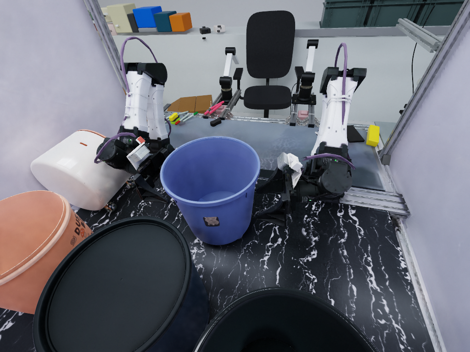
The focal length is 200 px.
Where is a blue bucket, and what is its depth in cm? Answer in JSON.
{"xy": [220, 166], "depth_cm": 66.2}
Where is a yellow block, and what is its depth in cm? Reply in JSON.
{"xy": [372, 134], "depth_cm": 95.9}
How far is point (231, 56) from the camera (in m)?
1.311
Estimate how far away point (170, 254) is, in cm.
36.2
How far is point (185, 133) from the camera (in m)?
1.116
